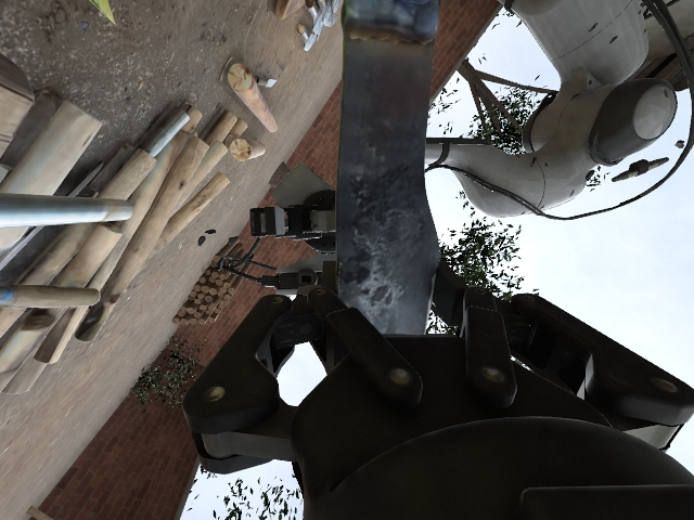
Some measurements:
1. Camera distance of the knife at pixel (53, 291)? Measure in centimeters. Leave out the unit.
41.9
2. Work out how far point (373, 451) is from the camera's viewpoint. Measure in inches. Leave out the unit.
2.5
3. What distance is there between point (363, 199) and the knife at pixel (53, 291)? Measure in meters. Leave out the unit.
0.546
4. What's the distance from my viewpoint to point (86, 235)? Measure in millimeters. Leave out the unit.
477
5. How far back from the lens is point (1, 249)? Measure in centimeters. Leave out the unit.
33.0
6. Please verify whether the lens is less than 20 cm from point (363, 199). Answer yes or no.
Yes
